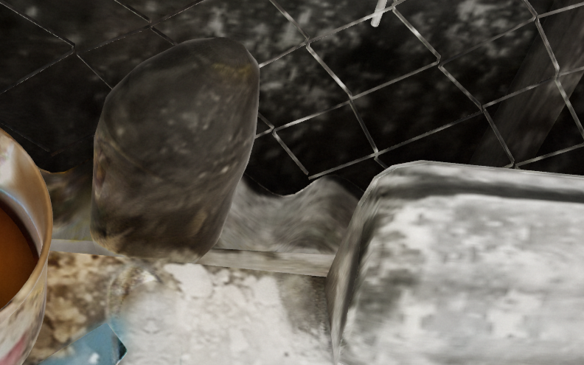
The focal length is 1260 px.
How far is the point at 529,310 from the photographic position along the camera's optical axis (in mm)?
744

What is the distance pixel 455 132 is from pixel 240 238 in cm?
30.0

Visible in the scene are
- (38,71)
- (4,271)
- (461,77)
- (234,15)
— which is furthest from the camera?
(461,77)

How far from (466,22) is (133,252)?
1.271 ft

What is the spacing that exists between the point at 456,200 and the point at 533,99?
329mm

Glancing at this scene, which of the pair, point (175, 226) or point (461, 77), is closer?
point (175, 226)

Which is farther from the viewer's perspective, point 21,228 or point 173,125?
point 21,228

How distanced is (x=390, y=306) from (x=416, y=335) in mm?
24

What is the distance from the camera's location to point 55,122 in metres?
1.096

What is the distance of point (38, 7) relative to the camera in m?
0.994

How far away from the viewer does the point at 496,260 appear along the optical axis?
0.721 metres

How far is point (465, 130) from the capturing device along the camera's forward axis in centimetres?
113.0

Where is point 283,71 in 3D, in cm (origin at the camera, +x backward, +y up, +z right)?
(-106.1, 9.4, -0.7)

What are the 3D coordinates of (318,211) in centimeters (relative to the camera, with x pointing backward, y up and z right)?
(-91.3, -2.1, 2.0)

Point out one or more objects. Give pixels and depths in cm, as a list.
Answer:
- blue-grey scraper [99, 350]: 72.2 cm

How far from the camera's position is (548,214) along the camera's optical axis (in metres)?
0.724

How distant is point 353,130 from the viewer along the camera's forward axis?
1123mm

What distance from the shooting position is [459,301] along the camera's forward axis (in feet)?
2.405
